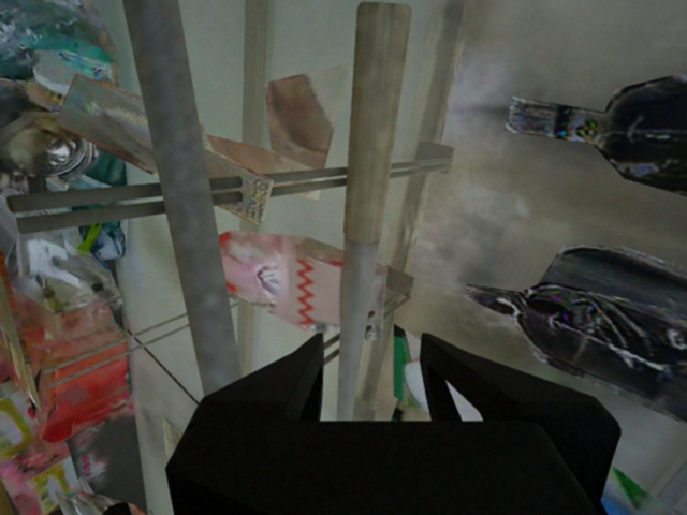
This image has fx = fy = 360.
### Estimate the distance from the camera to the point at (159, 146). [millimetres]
100

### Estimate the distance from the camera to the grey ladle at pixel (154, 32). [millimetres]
85

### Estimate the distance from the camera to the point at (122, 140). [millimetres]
204

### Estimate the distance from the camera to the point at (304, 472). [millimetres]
62

